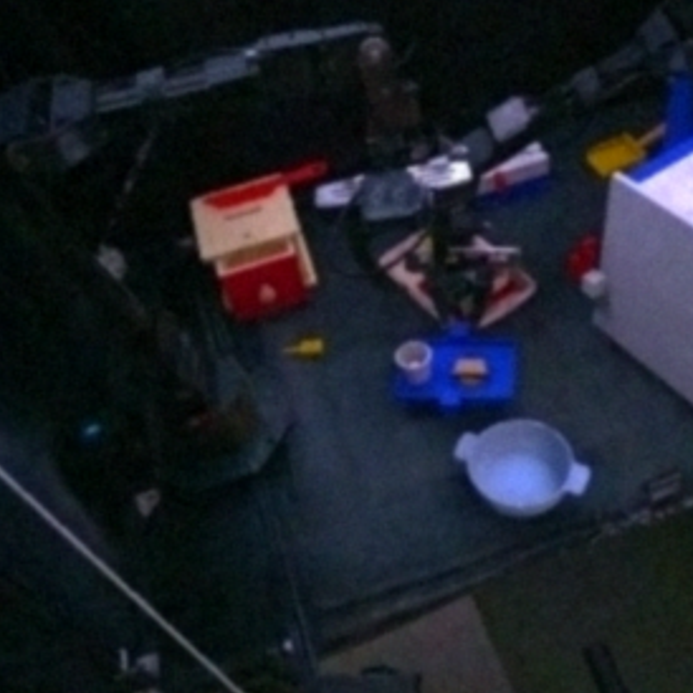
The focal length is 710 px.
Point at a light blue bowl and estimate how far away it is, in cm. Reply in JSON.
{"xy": [534, 481], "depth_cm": 86.0}
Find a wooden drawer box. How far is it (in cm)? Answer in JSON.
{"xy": [239, 221], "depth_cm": 106.0}
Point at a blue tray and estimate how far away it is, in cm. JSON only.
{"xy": [433, 390], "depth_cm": 92.2}
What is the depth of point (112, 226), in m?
1.166
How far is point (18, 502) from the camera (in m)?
0.631
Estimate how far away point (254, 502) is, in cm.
90.9
